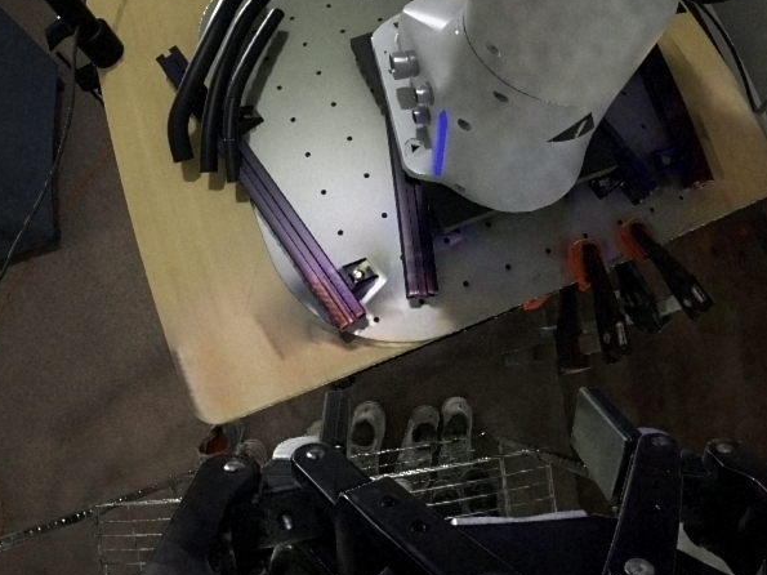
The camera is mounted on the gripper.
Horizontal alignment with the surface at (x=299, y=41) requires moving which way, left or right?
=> Left.
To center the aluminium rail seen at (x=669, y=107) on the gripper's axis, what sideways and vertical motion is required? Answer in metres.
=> Right by 0.266 metres / up by 0.170 metres.
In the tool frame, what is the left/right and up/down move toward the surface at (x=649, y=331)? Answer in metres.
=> Right by 0.268 metres / down by 0.062 metres.
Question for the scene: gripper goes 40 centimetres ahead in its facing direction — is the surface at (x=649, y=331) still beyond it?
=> Nope.
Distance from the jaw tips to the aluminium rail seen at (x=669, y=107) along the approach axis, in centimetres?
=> 30.2 centimetres.
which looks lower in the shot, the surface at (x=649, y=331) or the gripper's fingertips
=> The gripper's fingertips.
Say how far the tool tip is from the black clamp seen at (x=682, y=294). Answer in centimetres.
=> 34.2 centimetres.
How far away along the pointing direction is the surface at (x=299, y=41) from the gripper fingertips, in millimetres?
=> 363 millimetres.
